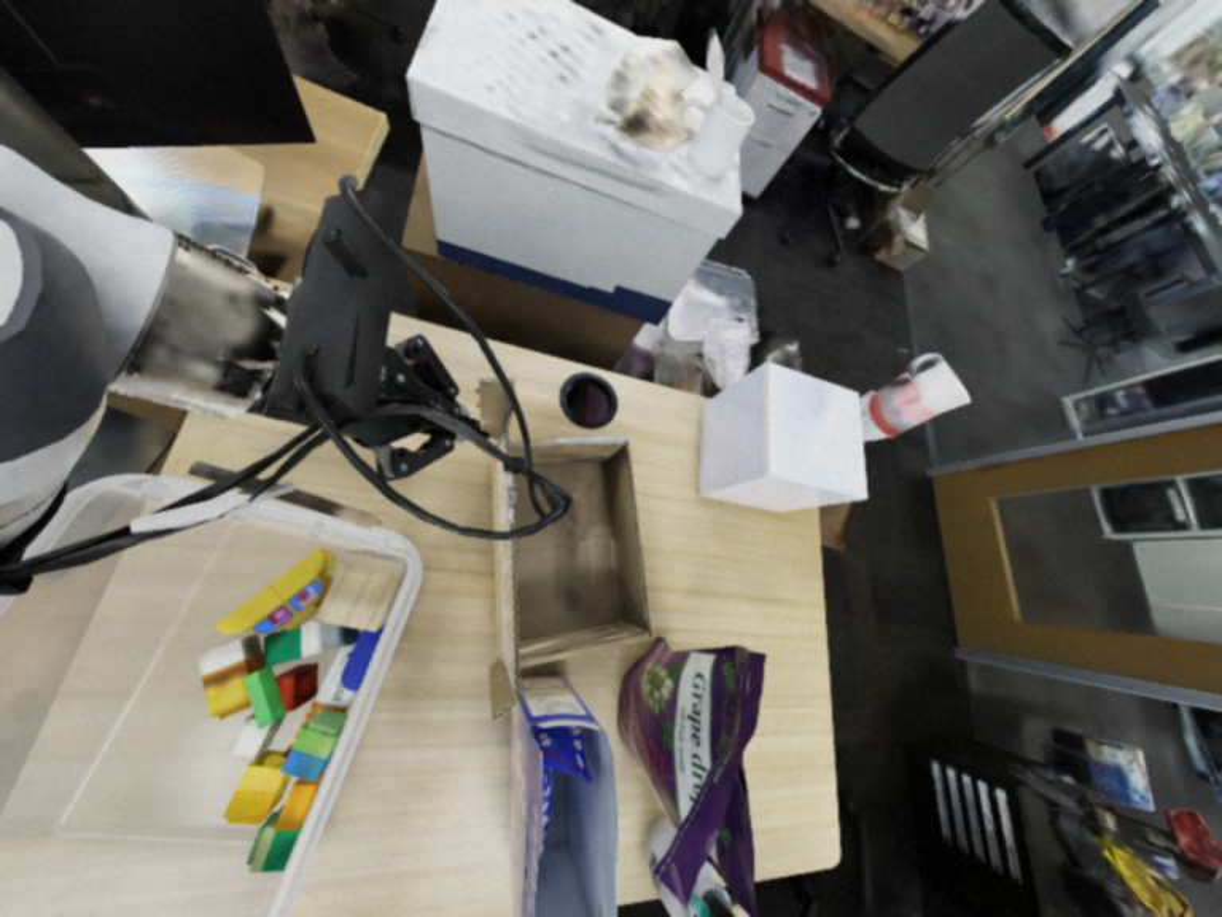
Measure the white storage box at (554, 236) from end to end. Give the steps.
True size ≈ 48.1 cm
Edge pixels: (429, 188), (684, 286)
Size in pixels = √((684 − 429)² + (286 − 188)²) = 273 px
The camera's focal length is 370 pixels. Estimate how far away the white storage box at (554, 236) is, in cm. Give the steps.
Depth = focal length × true size ÷ size in pixels = 370 × 48.1 ÷ 273 = 65.2 cm
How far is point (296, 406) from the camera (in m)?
0.166
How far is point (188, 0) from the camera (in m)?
0.382
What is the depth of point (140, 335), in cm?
16.5
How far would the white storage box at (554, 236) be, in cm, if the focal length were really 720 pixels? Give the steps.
Depth = focal length × true size ÷ size in pixels = 720 × 48.1 ÷ 273 = 126.9 cm
